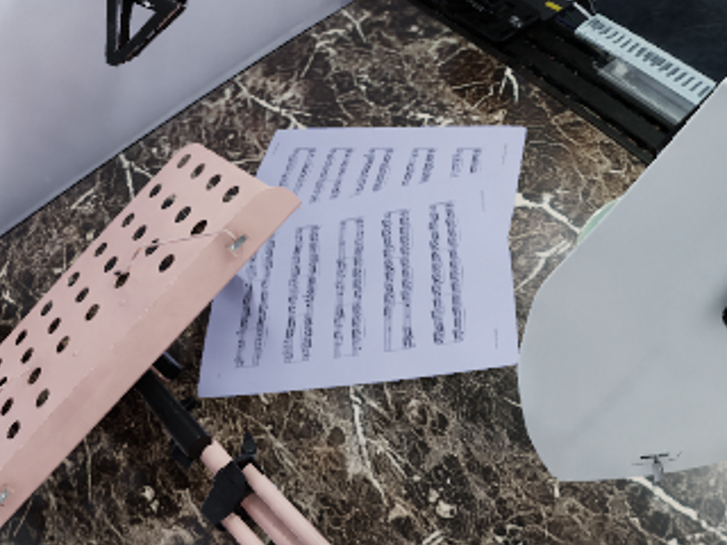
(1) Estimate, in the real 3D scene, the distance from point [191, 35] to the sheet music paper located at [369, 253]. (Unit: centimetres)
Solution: The real-world distance between point [191, 35] and the sheet music paper located at [369, 253] is approximately 44.0 cm.
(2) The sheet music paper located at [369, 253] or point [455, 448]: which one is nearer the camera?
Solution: Between the sheet music paper located at [369, 253] and point [455, 448], the one closer to the camera is point [455, 448].
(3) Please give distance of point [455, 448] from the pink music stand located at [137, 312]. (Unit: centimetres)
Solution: In the real scene, point [455, 448] and the pink music stand located at [137, 312] are separated by 29.5 cm, point to point.
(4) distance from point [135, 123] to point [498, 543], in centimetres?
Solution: The real-world distance between point [135, 123] and point [498, 543] is approximately 73.6 cm.
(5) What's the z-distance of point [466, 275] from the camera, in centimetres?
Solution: The scene depth at point [466, 275] is 65.3 cm.
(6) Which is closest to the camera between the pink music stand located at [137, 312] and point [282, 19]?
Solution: Between the pink music stand located at [137, 312] and point [282, 19], the lens is nearest to the pink music stand located at [137, 312].
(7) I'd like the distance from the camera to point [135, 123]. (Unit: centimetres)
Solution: The picture puts point [135, 123] at a depth of 98.2 cm.
